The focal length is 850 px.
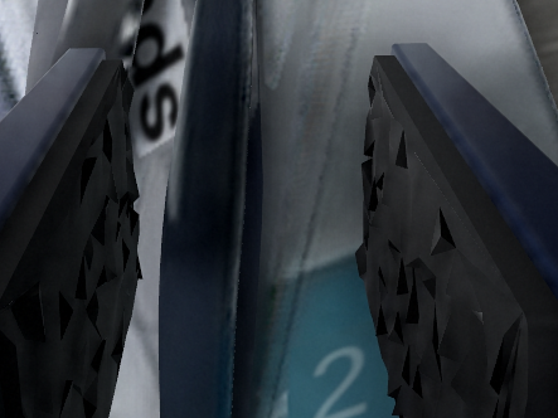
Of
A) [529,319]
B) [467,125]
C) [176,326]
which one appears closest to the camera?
[529,319]

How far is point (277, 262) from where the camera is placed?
11.3cm

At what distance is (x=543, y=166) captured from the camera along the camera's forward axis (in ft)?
0.180

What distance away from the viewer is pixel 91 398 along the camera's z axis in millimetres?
62

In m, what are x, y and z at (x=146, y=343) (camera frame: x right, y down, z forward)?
(-0.018, 0.018, 0.112)

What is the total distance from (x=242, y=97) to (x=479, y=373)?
0.061 meters

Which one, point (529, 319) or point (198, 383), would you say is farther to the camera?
point (198, 383)

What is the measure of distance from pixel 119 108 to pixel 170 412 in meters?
0.047

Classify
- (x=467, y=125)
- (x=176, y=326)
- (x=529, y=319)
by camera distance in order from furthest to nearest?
(x=176, y=326) → (x=467, y=125) → (x=529, y=319)

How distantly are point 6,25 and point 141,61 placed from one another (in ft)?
0.061

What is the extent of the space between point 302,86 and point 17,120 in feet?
0.178

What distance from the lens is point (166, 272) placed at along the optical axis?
0.343 ft

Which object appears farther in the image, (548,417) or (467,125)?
(467,125)

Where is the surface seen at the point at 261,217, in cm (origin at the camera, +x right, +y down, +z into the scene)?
(-0.2, 0.1, 11.0)

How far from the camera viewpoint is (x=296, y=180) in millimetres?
112

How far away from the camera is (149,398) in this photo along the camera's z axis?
0.113 meters

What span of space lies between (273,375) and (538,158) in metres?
0.065

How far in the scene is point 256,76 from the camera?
11.0cm

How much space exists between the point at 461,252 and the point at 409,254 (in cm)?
1.2

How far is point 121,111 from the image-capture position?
0.079 meters

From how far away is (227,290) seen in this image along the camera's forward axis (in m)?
0.105

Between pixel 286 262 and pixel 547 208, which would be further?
pixel 286 262

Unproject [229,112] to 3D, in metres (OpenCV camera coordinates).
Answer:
(-0.006, -0.012, 0.101)
